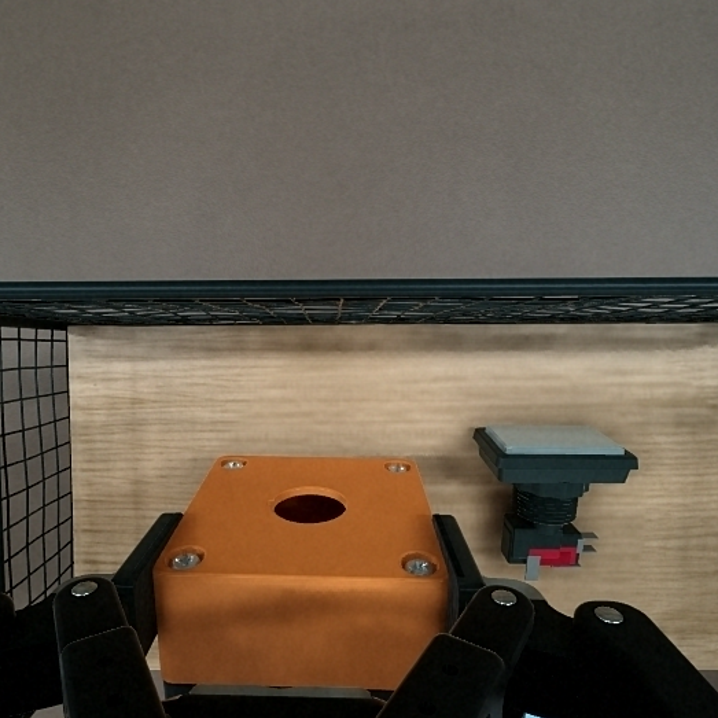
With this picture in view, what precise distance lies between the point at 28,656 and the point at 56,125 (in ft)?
1.269

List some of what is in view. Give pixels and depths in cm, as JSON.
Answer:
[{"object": "switch", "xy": [551, 457], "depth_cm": 19.4}, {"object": "black wire shelf", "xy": [139, 430], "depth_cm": 22.1}]

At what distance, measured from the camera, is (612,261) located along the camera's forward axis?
393 millimetres

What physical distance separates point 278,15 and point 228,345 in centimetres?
28.4

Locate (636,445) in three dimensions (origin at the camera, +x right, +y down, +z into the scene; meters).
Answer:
(0.118, 0.037, 0.231)

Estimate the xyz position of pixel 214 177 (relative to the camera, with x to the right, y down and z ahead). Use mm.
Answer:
(-104, -130, 379)

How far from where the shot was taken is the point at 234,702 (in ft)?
0.268

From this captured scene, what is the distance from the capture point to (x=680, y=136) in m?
0.393

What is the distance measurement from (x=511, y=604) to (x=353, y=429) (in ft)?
0.411

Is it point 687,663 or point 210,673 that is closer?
point 687,663

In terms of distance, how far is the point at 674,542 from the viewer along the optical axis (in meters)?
0.233

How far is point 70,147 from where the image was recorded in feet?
1.227

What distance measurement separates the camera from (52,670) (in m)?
0.100

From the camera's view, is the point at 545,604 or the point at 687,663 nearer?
the point at 687,663

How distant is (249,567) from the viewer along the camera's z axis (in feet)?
0.416

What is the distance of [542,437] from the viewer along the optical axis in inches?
8.13

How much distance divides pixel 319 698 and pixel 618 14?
46.6cm

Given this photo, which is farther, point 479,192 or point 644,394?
point 479,192
